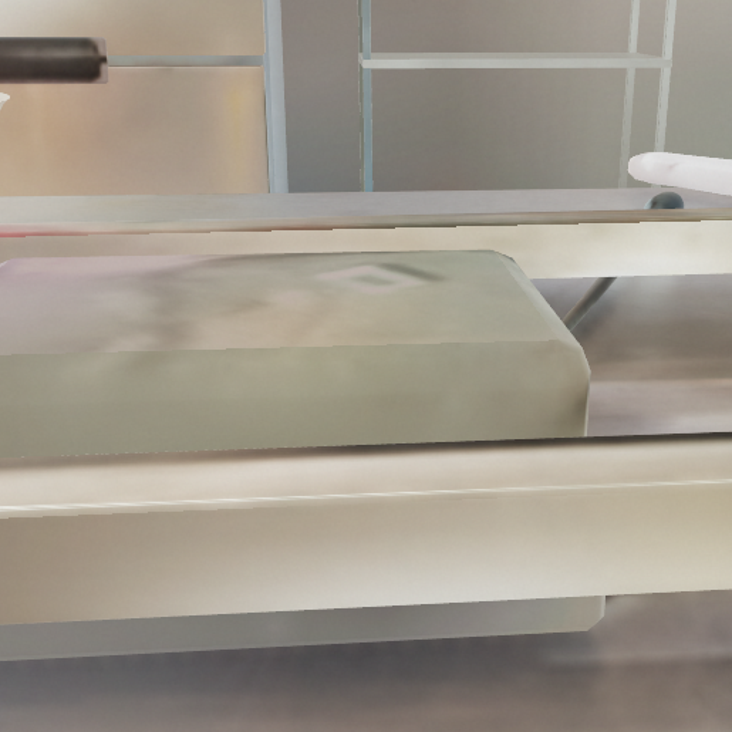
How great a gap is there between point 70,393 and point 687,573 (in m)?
0.12

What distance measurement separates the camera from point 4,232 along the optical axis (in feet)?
1.05

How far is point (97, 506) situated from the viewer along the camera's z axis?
0.492 ft

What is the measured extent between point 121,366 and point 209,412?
0.02 metres

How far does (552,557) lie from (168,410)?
87 mm

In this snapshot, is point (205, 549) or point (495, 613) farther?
point (495, 613)

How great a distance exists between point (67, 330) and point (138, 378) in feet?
0.09

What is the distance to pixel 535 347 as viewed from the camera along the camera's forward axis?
0.21 meters

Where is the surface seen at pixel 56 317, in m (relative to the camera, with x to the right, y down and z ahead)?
(-0.069, -0.011, 0.233)

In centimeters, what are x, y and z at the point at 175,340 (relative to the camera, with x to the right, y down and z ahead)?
(-3.9, -0.5, 21.7)

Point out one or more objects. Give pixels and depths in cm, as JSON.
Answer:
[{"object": "white handled kitchen knife", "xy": [695, 174], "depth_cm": 67.0}]

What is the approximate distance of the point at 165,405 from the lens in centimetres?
20.6

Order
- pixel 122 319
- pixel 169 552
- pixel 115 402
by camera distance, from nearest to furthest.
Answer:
pixel 169 552 → pixel 115 402 → pixel 122 319

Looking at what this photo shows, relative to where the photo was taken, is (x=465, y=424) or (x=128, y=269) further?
(x=128, y=269)

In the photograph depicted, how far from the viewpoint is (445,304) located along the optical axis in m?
0.24

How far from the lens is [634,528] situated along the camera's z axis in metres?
0.15

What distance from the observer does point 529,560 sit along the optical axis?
0.510ft

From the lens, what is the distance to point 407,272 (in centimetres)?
26.9
